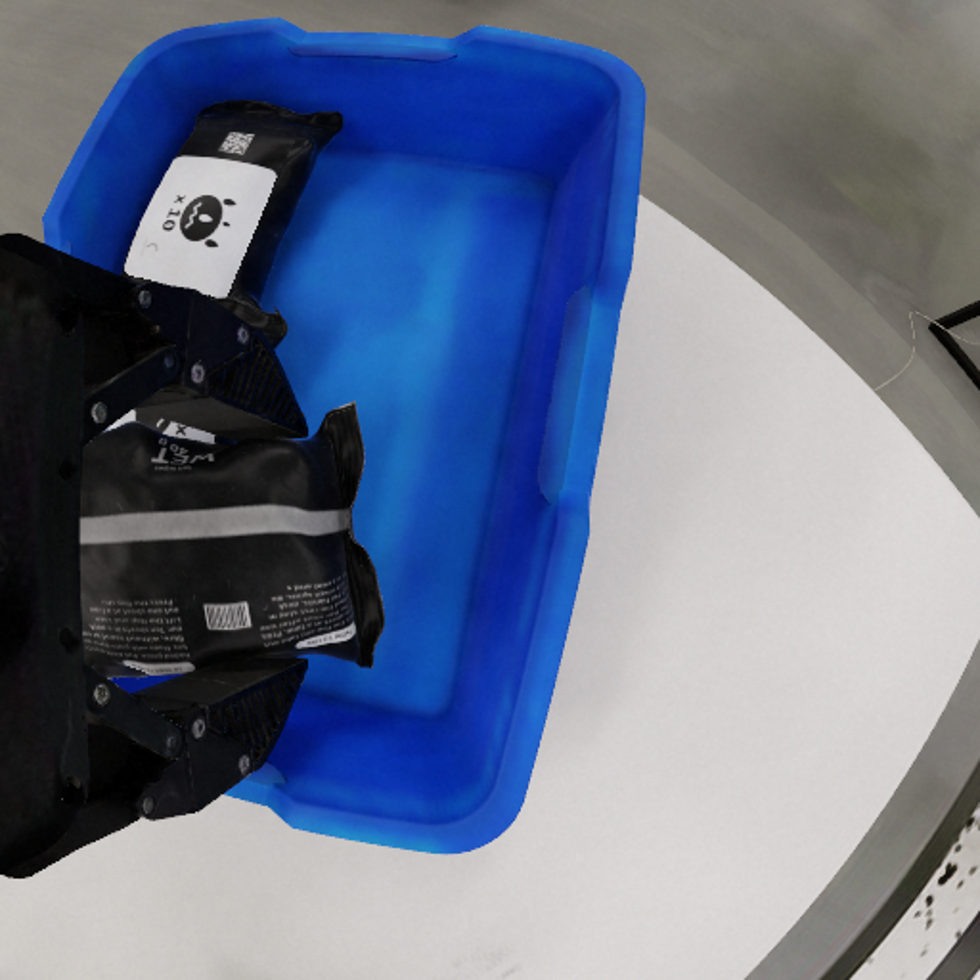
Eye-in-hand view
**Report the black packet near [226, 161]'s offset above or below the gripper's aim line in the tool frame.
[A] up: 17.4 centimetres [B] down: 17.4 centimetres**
A

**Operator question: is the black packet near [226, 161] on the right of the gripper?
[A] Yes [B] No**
B

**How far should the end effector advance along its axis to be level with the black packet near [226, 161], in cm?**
0.6 centimetres

